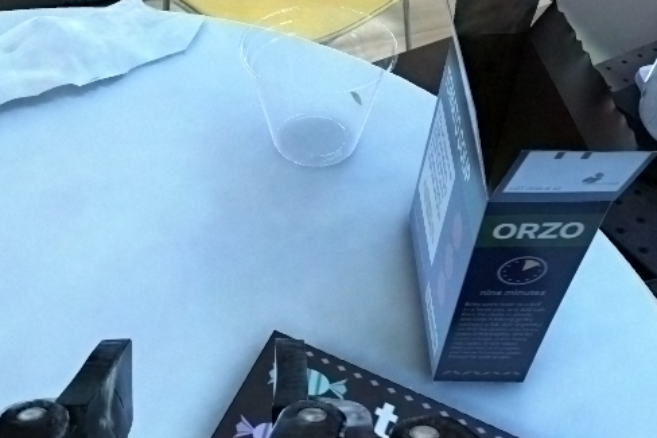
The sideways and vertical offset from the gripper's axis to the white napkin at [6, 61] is 18 cm to the left and 9 cm up.
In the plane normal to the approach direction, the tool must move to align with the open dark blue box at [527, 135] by 13 cm to the right and 5 cm up.
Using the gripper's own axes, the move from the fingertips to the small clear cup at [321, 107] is 4 cm to the right, 6 cm up and 23 cm forward.
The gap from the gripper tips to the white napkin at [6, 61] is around 39 cm.
